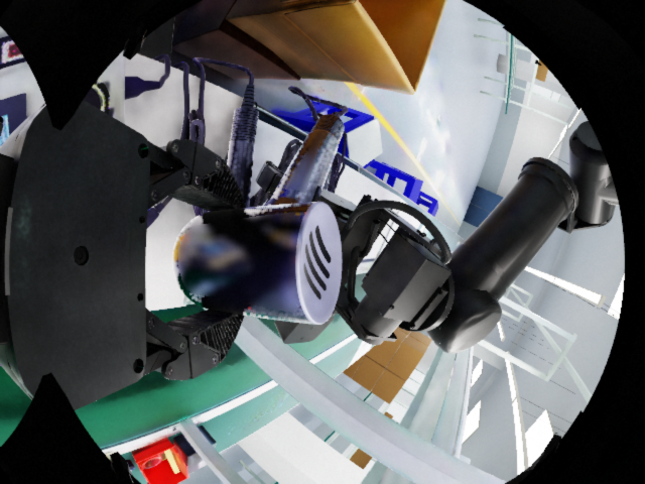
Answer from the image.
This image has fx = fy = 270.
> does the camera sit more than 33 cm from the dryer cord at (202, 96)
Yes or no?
no
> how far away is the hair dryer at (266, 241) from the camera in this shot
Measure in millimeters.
129 mm
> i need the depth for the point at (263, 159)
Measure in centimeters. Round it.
40 cm
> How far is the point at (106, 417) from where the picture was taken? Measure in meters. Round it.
0.32 m
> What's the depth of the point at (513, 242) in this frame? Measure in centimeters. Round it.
22 cm
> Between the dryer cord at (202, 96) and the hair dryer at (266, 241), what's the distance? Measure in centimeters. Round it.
23 cm
